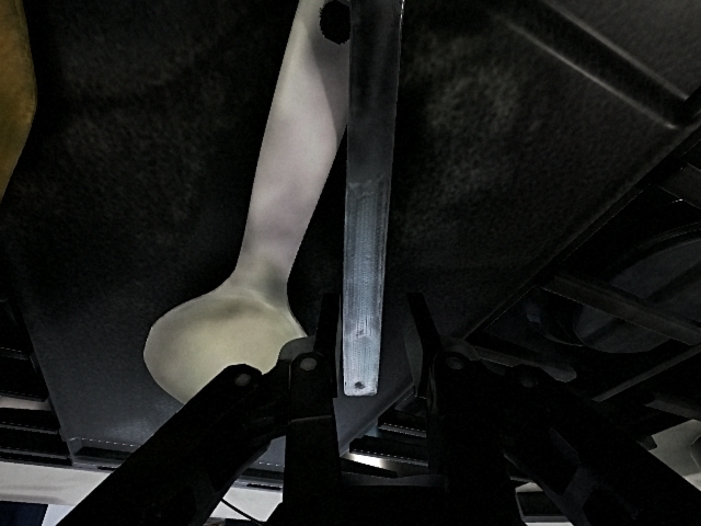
Determine whether the point at [669, 376] is located at a distance greater than 100 millimeters from the camera. yes
what's the real distance the point at [496, 41] to the point at [73, 389] 308 millimeters
distance from the point at [669, 376] to the point at [280, 30]? 396 millimeters
At what distance from the camera does the point at [290, 286] appear? 156 millimeters
How far back from the lens is the point at [437, 168]? 117 millimeters
